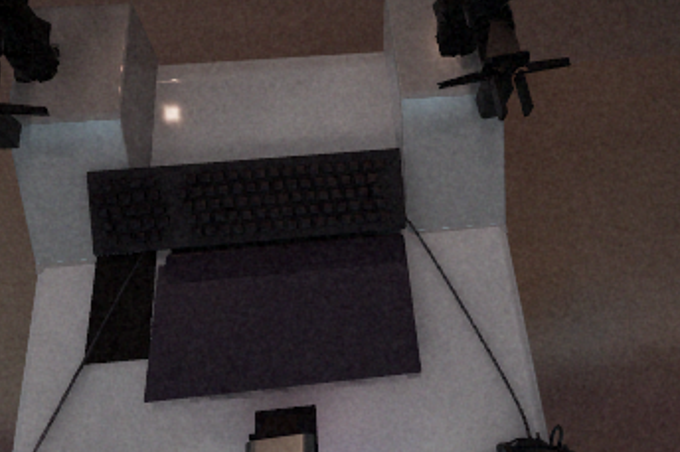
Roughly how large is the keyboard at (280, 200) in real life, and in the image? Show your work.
Real size ≈ 43.4 cm
Opposite edges: (91, 215), (403, 191)
Size in the image = √((403 - 91)² + (215 - 191)²) = 313 px
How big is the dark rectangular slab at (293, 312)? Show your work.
Real size ≈ 35.6 cm
Opposite edges: (152, 328), (412, 300)
Size in the image = √((412 - 152)² + (328 - 300)²) = 262 px
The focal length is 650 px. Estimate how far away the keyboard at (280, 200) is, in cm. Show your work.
Depth = focal length × real size / size in the image = 650 × 43.4 / 313 = 90.1 cm
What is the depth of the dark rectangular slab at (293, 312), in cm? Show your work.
Depth = focal length × real size / size in the image = 650 × 35.6 / 262 = 88.3 cm
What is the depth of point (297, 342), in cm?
87.9
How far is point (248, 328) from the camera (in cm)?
88.9
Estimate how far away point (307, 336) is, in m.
0.885
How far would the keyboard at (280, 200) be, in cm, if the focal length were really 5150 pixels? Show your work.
Depth = focal length × real size / size in the image = 5150 × 43.4 / 313 = 714.1 cm
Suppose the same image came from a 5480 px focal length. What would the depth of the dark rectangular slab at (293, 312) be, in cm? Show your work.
Depth = focal length × real size / size in the image = 5480 × 35.6 / 262 = 744.6 cm
